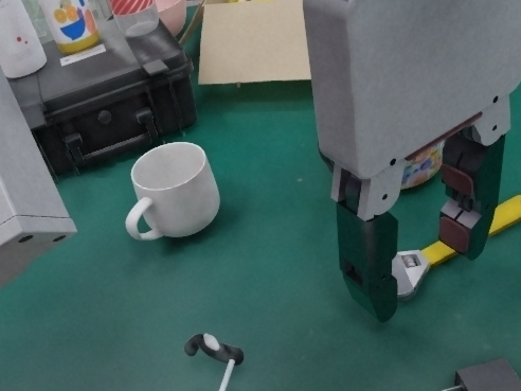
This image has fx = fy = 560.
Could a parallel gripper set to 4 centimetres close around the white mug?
no
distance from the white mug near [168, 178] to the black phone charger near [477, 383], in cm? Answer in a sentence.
The distance is about 40.1 centimetres.
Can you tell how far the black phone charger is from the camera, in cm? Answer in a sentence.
I'd say 42.7 centimetres.
